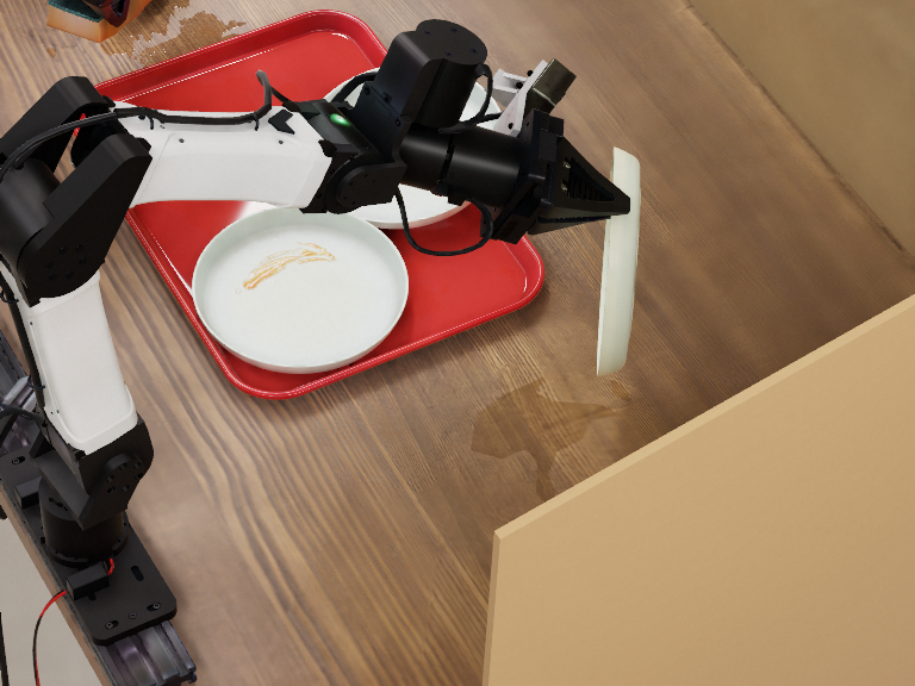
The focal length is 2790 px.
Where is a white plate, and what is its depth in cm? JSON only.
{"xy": [626, 263], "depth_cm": 214.2}
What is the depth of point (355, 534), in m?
2.237
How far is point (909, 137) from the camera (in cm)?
238.4
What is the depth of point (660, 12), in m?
2.640
